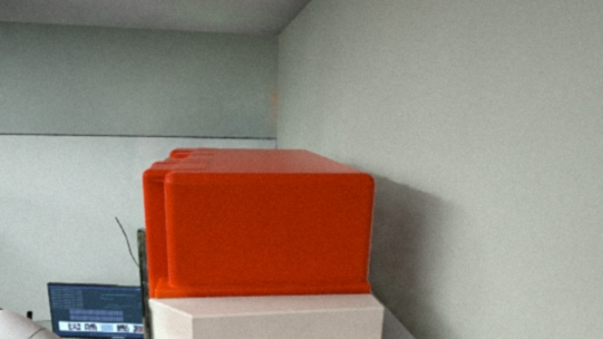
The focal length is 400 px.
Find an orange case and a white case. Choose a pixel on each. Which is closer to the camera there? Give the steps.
Orange case: pixel (317, 245), depth ≈ 78.1 cm
White case: pixel (210, 319), depth ≈ 70.7 cm
Compare the depths: 70.7 < 78.1
Closer: white case
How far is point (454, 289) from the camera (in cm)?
82.2
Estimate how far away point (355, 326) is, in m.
0.75
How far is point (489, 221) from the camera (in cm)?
71.4
